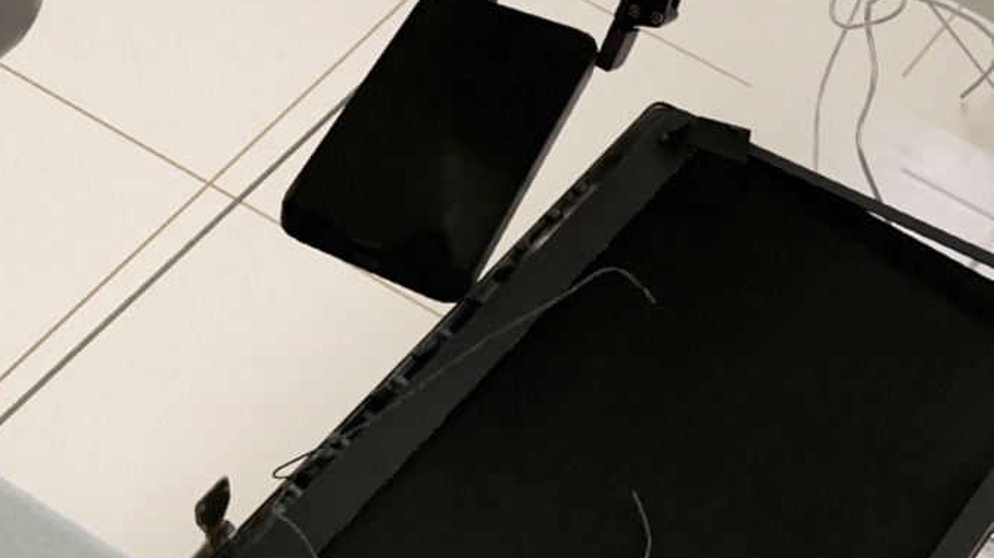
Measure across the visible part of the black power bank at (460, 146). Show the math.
Physical size ≈ 8.3 cm
Edges: (356, 88), (529, 185)
Size in pixels = sqrt((529 - 356)^2 + (185 - 88)^2) = 198 px
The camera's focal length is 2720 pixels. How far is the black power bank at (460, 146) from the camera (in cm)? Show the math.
Depth = focal length * physical size / size in pixels = 2720 * 8.3 / 198 = 114.0 cm
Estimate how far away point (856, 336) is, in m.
1.064
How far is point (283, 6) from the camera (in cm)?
245.4
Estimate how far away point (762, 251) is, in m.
1.090
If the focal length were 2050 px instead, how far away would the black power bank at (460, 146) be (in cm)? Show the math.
Depth = focal length * physical size / size in pixels = 2050 * 8.3 / 198 = 85.9 cm
